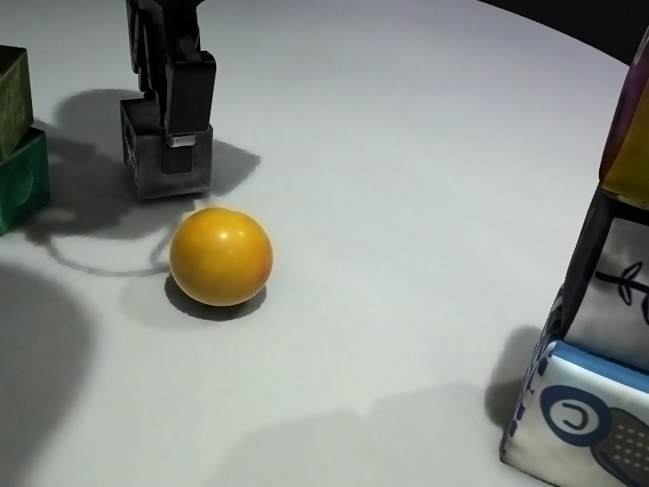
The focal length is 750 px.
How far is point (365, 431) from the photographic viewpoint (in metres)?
0.401

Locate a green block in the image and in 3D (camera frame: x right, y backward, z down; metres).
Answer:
(2,189), at (-0.207, -0.484, -0.035)

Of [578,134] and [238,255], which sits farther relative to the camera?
[578,134]

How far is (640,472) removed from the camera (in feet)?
1.183

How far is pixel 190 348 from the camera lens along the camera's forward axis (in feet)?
1.423

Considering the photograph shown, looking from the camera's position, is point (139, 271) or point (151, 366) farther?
point (139, 271)

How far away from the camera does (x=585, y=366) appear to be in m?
0.348

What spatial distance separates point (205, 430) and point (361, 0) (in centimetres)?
75.2

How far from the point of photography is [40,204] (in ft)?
1.719

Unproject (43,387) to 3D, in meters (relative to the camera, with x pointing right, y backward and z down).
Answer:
(-0.148, -0.397, 0.076)

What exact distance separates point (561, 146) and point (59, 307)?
1.608 ft

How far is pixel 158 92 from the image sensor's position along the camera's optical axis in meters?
0.495

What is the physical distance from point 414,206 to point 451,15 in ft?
1.654

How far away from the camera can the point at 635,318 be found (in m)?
0.333

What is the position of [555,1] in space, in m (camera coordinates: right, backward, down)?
(0.570, -1.832, -0.598)

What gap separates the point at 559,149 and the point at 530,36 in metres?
0.323

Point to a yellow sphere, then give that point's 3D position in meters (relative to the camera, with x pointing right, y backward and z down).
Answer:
(214, 240), at (-0.063, -0.432, -0.002)

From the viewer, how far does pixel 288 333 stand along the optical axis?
0.455 m

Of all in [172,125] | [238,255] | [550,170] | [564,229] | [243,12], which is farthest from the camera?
[243,12]

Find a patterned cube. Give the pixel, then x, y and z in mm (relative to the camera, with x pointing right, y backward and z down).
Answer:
(594, 416), at (128, -355, 82)
